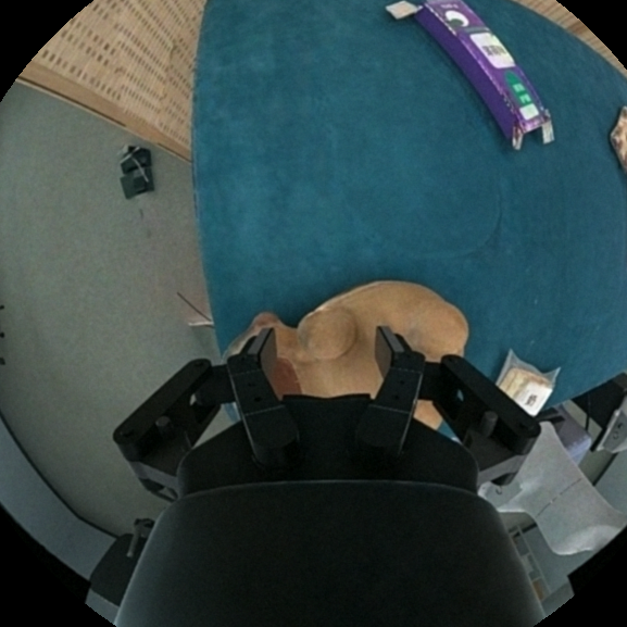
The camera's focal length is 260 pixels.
Which is in closer range of the fingertips, the purple carton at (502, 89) or the point at (328, 365)?
point at (328, 365)
If the end effector travels 75 mm straight along where it's pointed, does it stop short of the point at (533, 459)? Yes or no?
no
how much further forward from the jaw tips to the point at (324, 391)
Use millimeters. Digits only.
21
